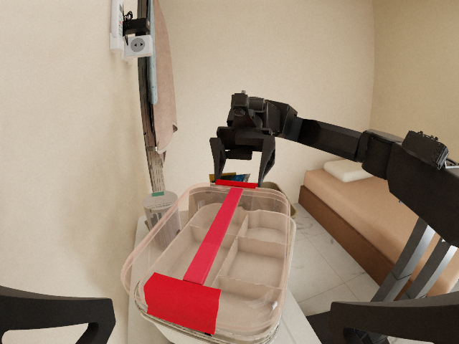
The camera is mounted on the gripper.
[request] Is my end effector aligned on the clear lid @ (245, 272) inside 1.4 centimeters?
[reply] No
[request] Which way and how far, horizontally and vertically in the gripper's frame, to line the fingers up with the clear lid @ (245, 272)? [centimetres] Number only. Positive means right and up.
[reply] (1.9, -1.9)
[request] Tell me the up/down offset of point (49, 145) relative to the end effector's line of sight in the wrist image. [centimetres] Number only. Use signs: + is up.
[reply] 10.1
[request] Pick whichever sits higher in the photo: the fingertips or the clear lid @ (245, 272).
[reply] The clear lid @ (245, 272)
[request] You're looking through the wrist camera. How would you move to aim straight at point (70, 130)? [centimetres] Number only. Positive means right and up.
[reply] (-19.6, 13.2)
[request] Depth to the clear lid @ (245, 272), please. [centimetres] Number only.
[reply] 19.2
